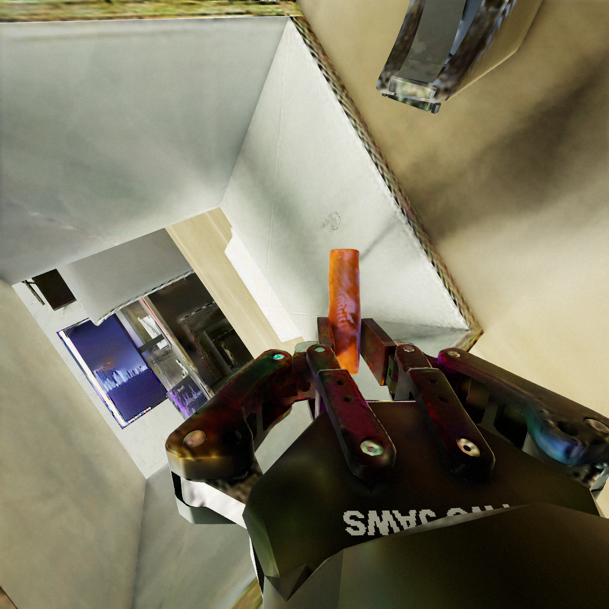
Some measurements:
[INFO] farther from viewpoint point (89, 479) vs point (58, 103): point (89, 479)
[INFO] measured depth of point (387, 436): 76 mm
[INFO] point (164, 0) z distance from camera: 178 mm
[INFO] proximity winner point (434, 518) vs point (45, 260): point (434, 518)
